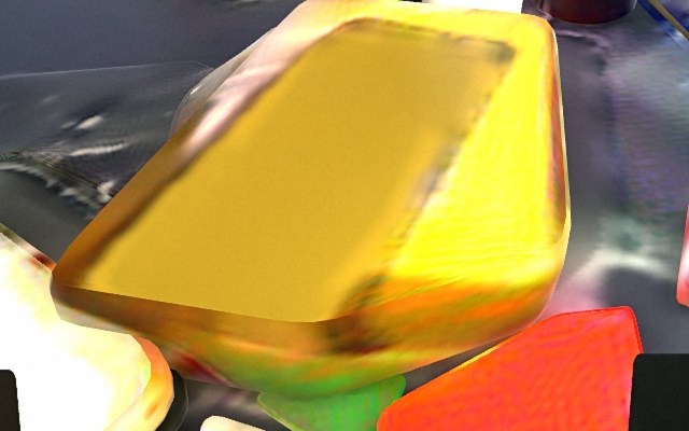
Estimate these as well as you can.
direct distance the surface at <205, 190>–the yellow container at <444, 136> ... 8 centimeters
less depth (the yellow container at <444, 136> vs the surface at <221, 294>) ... The surface at <221, 294>
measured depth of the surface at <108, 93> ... 30 centimeters
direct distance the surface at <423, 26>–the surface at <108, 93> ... 15 centimeters
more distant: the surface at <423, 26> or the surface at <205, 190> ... The surface at <423, 26>
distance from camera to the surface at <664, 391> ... 8 centimeters
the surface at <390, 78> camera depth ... 24 centimeters
